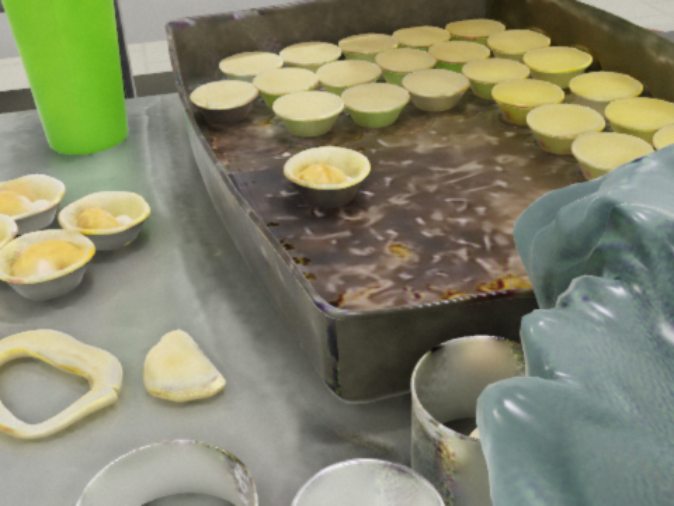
the yellow dough ring offcut near (84,364) minus the spot at pixel (628,366) depth - 16 centimeters.
real distance the yellow dough ring offcut near (84,364) to the closed pie near (371,110) - 29 centimeters.
the closed pie near (371,110) observed depth - 59 centimeters.
